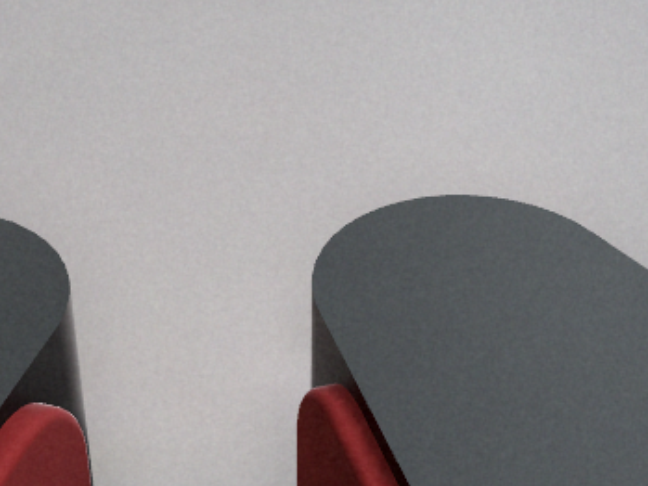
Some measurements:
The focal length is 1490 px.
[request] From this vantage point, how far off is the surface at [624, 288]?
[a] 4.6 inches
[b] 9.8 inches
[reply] a
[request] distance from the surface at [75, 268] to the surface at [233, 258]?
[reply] 0.7 inches
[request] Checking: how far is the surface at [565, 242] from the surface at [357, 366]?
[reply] 0.9 inches
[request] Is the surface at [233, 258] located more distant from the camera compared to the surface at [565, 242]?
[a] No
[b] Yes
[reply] b
